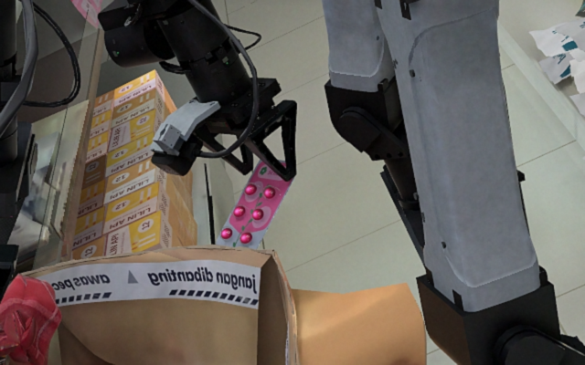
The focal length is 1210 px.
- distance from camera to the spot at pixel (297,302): 1.072m
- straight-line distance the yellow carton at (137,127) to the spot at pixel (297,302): 1.205m
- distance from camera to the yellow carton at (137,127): 2.223m
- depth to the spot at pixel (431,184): 0.709m
